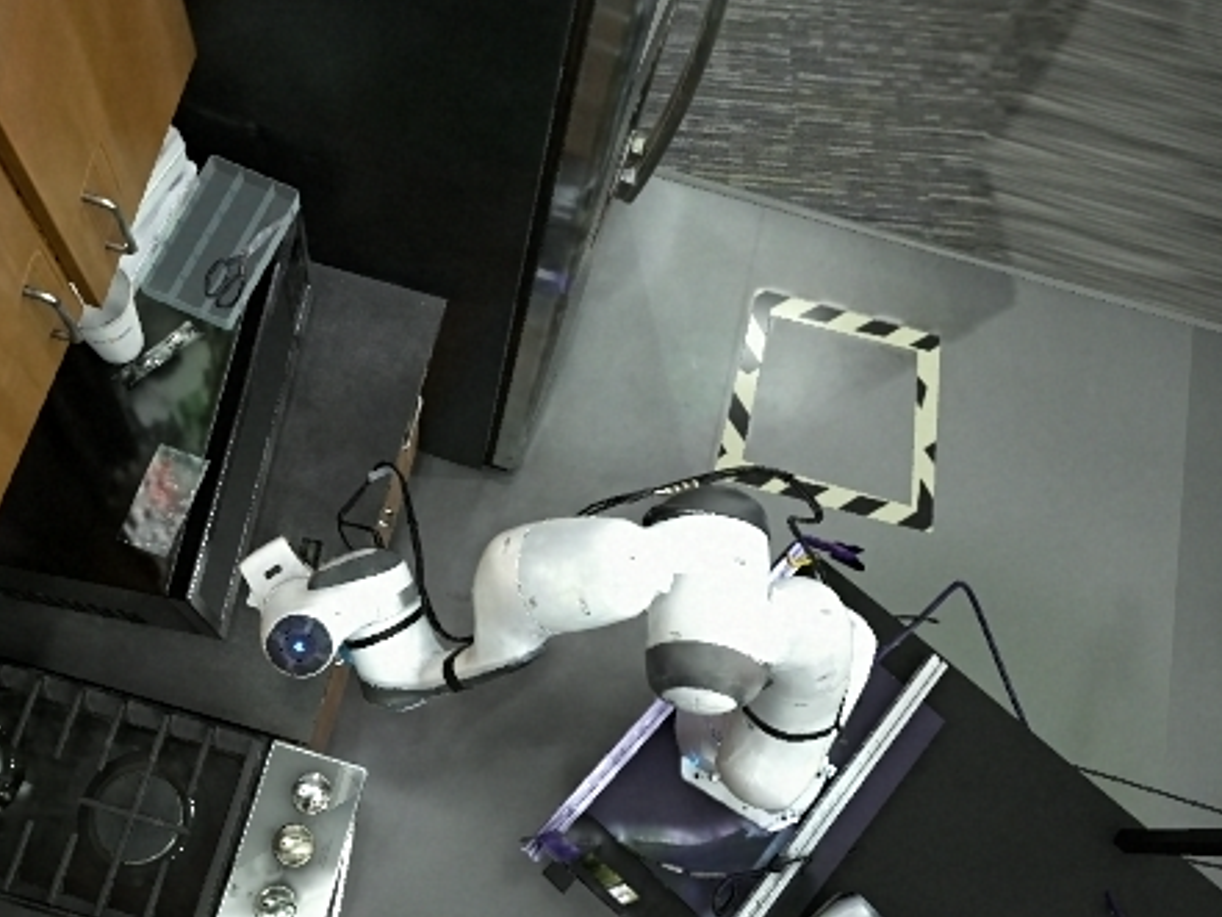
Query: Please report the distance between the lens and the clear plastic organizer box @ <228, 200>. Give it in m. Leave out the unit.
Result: 1.49
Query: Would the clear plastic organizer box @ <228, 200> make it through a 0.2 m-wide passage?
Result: Yes.
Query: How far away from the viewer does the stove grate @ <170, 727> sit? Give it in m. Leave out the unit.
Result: 1.50
